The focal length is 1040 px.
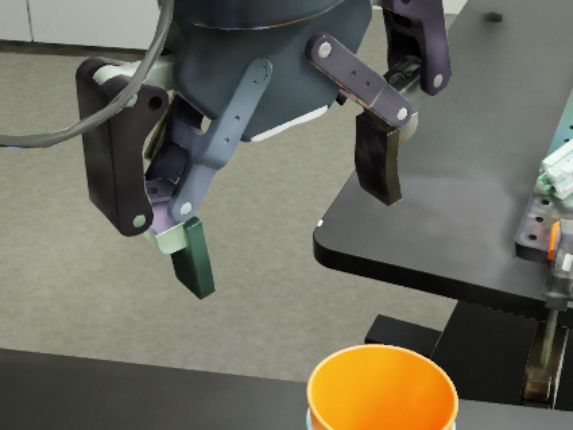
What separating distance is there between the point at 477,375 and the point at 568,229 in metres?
0.784

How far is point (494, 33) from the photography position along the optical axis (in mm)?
1110

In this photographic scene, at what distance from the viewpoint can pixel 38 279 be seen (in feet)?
6.475

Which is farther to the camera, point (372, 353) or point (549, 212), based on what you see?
point (549, 212)

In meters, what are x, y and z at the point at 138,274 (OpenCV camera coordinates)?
(-0.285, 0.114, 1.995)

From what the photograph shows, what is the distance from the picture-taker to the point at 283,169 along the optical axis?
2.327 m

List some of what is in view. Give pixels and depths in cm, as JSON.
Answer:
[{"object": "orange cup", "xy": [362, 386], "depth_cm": 58.5}]

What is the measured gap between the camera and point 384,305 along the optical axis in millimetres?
1933

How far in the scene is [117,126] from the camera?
344 millimetres

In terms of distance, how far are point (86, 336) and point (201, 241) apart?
149.8 cm

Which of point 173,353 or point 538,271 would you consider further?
point 173,353

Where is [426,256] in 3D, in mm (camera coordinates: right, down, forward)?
(105, 31, 788)

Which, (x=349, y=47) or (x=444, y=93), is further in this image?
(x=444, y=93)

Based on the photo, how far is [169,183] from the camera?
0.387 m

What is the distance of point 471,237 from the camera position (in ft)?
2.652

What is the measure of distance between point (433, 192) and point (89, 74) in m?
0.544

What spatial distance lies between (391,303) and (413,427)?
1.357 metres

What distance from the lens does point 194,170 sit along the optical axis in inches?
14.70
